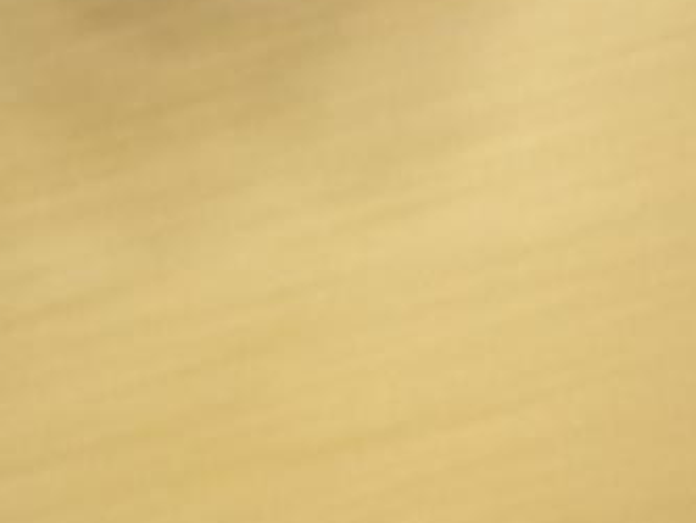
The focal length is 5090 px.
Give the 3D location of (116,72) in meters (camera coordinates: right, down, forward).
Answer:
(-0.036, -0.029, 0.784)

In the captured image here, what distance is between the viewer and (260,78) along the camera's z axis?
78.0cm

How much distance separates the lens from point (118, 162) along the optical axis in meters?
0.78

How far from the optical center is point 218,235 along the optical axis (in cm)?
77.2

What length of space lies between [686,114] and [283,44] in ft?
0.21

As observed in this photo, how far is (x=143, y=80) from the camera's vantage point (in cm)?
78.3

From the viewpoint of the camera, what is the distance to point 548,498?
748mm

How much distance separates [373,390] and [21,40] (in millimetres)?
82

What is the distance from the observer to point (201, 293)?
768 mm

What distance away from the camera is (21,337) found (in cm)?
77.0

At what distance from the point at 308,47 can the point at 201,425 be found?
0.06m

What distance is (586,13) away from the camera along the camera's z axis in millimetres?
777

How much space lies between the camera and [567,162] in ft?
2.52

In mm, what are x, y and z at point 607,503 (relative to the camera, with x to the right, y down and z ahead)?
(38, 35, 747)

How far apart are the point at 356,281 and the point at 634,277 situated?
42 mm

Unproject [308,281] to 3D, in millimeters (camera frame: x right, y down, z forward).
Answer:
(-6, 3, 767)
